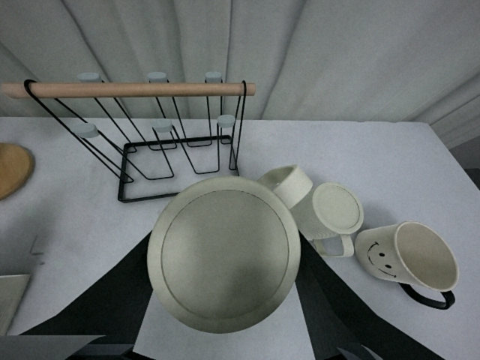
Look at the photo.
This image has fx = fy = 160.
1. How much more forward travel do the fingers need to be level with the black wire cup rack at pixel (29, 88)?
11.2 cm
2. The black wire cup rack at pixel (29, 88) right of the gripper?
no
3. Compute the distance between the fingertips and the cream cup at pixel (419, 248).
36.9 cm
